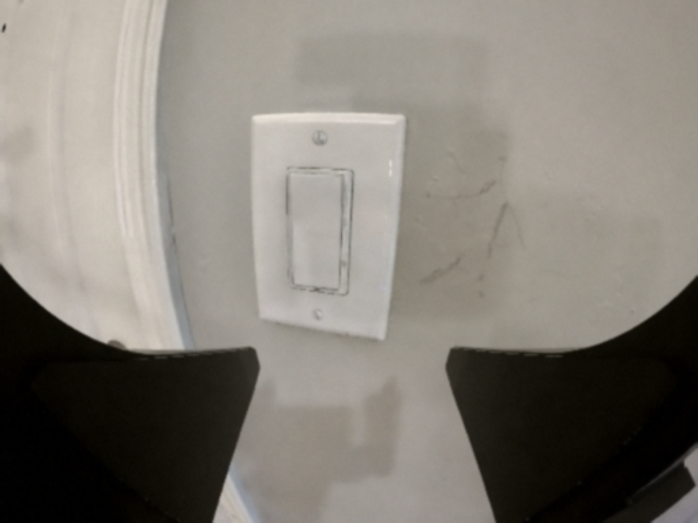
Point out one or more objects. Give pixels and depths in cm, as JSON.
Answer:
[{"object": "light switch rocker", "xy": [316, 236], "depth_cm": 15.7}]

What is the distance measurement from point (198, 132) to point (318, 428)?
0.230m

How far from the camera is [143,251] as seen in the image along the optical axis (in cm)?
18.2

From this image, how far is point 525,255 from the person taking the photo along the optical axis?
0.145 meters

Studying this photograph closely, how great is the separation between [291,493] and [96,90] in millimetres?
452

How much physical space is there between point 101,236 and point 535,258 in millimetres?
336

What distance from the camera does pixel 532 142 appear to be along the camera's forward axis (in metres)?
0.126

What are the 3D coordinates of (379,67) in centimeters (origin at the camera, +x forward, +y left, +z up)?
(12.9, -1.5, 9.4)

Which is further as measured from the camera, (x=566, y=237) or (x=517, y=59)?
(x=566, y=237)

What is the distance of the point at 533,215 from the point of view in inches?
5.42

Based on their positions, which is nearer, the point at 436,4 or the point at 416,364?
the point at 436,4

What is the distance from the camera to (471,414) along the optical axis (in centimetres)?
8.6

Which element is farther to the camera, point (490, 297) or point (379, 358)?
point (379, 358)

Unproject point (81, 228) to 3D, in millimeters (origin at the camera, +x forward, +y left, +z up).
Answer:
(226, 268, 33)

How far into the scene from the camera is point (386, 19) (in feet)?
0.391

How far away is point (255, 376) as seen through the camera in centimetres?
10.8

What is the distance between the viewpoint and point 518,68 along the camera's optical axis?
0.114 m

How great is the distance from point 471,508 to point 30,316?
371 mm
